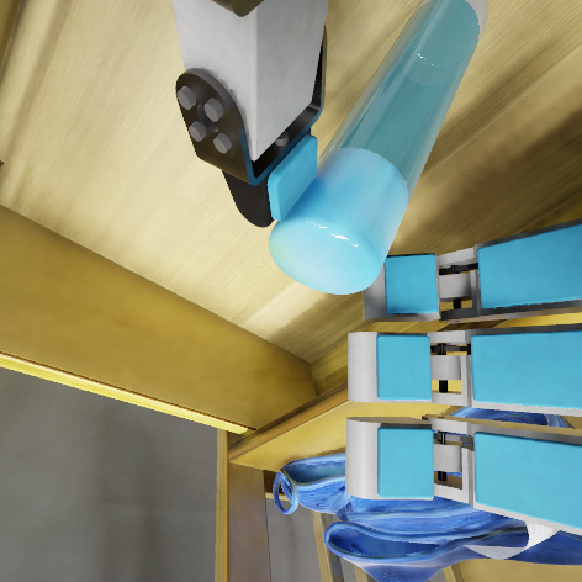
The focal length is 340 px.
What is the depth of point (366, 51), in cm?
17.4
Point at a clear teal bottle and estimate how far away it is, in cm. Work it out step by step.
Pixel: (437, 53)
Opposite edges: (381, 63), (453, 99)
Size in pixels = √((453 - 381)² + (99 - 63)²) = 80 px
Physical size ≈ 3.1 cm
Distance from the camera = focal length × physical size / size in pixels = 340 × 3.1 / 80 = 13.2 cm
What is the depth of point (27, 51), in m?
0.163
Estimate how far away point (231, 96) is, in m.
0.071
